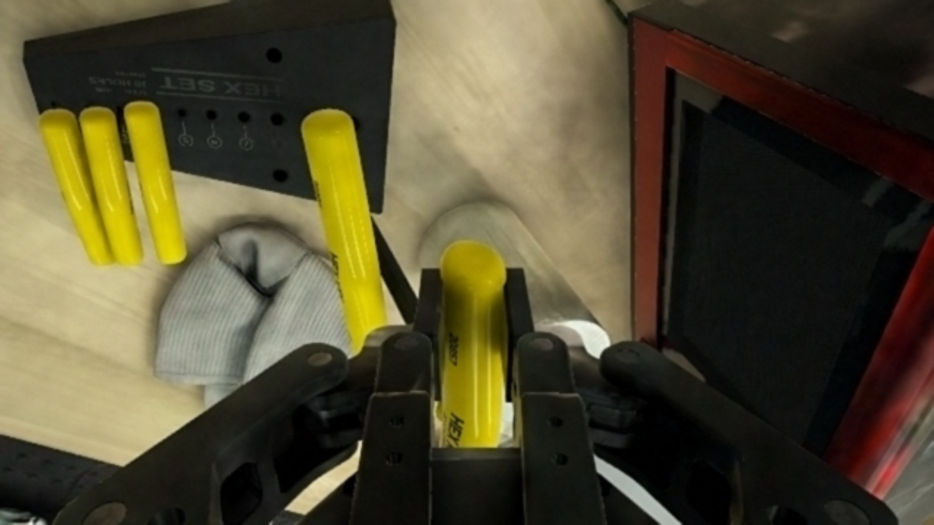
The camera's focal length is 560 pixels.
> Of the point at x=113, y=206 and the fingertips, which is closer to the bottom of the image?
The fingertips are nearer the bottom of the image than the point at x=113, y=206.
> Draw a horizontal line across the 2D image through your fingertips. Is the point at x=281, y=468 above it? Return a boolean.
False.
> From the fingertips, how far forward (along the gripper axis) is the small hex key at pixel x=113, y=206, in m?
Around 0.081 metres to go.
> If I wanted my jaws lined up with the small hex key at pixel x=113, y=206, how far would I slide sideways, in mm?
Estimate: 158 millimetres left.
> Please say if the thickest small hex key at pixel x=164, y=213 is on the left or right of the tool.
It's left for the thickest small hex key at pixel x=164, y=213.
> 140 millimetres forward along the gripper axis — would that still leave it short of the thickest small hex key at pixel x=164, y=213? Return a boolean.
False
